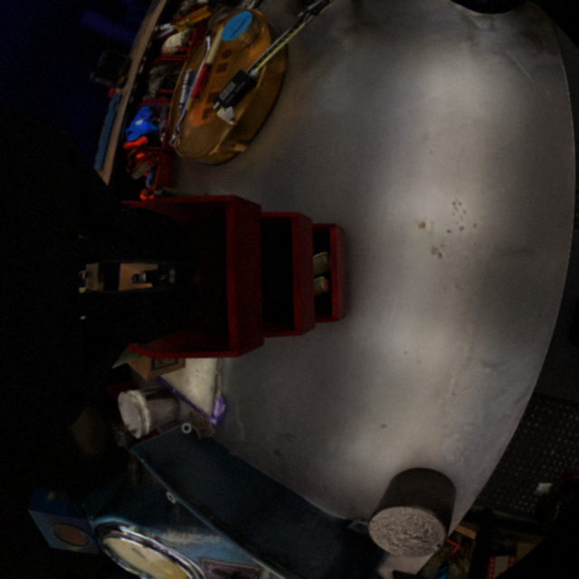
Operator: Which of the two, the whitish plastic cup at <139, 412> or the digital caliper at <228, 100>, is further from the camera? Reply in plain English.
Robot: Comparing the whitish plastic cup at <139, 412> with the digital caliper at <228, 100>, the object at greater depth is the whitish plastic cup.
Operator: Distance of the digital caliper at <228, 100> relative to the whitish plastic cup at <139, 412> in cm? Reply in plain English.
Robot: The actual distance between the whitish plastic cup at <139, 412> and the digital caliper at <228, 100> is close to 52.3 centimeters.
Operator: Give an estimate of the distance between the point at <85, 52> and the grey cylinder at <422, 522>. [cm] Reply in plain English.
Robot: The direct distance between the point at <85, 52> and the grey cylinder at <422, 522> works out to 89.9 centimeters.
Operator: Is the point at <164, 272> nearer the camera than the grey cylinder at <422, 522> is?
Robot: Yes
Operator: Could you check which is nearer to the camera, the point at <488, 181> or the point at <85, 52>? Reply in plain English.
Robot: Out of the point at <488, 181> and the point at <85, 52>, closest to the camera is the point at <488, 181>.
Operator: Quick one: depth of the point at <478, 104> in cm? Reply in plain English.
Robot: The point at <478, 104> has a depth from the camera of 23.0 centimeters.
